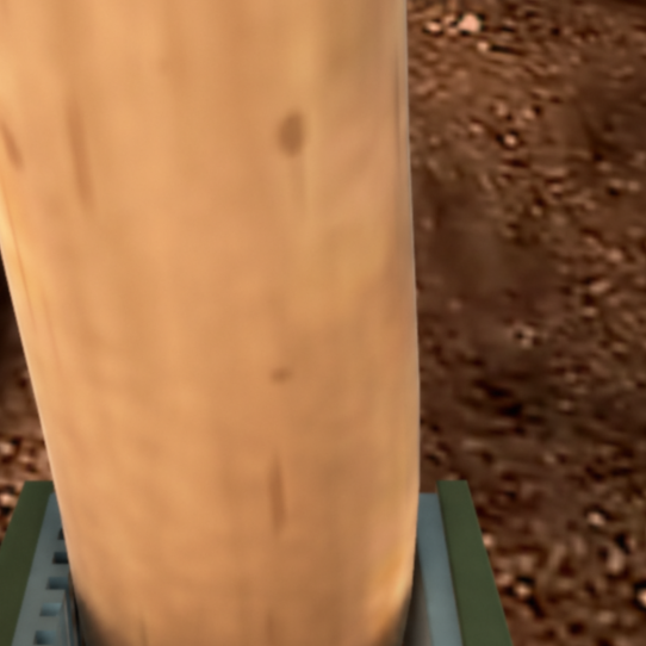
Find the distance between the spot at (521, 106) and the camera.
A: 433 millimeters B: 252 millimeters C: 742 millimeters
A
What's the camera's distance to the spot at (235, 567)?
A: 125 millimeters B: 69 millimeters C: 228 millimeters
A
What's the distance from my viewpoint to the spot at (280, 378)?
A: 157 millimeters B: 111 millimeters
B
Guess how far the spot at (635, 175) is from the lens.
A: 247 millimeters B: 423 millimeters
B
depth from camera for the spot at (445, 455)
A: 204 millimeters B: 385 millimeters
B
what's the real distance the spot at (635, 175) to the spot at (445, 455)
A: 206 millimeters B: 110 millimeters
B
